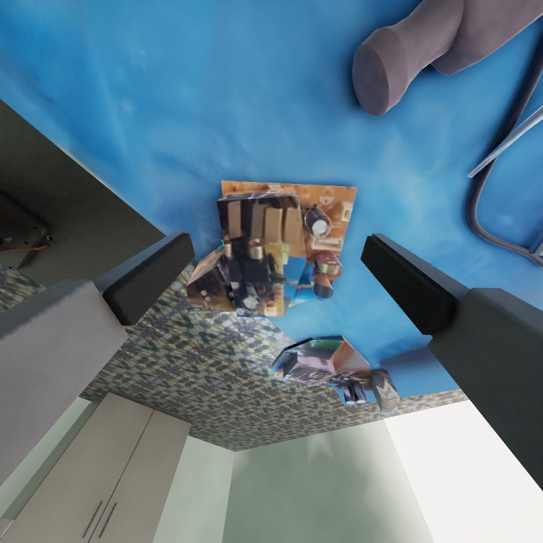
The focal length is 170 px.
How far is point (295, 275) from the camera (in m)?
0.116
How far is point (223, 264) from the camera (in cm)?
11.6
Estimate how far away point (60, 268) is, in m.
0.439
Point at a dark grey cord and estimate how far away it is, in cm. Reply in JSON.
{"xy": [476, 227], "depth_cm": 11.9}
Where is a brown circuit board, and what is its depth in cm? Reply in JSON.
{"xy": [289, 233], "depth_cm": 10.2}
